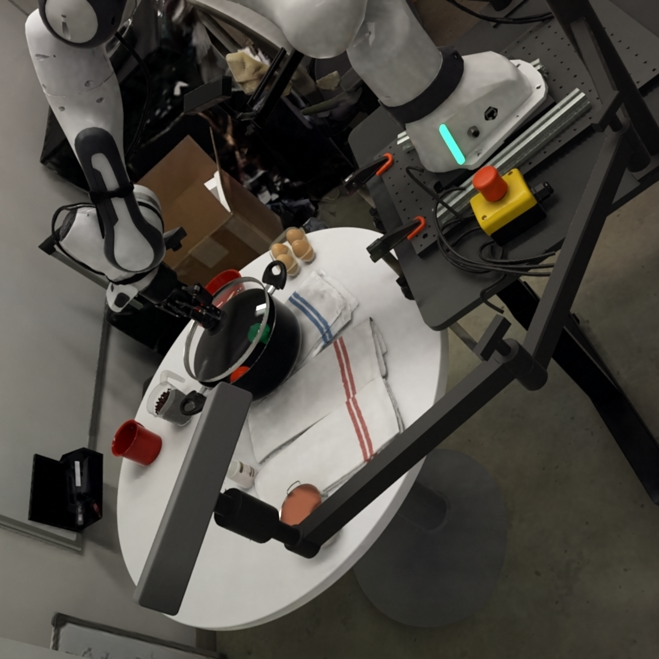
camera-to-small bottle at <247, 472> distance:
4.7 feet.
camera-to-emergency stop button at <489, 184> distance:
3.3 feet.
camera-to-white towel at <355, 366> distance:
4.6 feet.
camera-to-clear glass lid at <242, 296> distance:
4.9 feet.
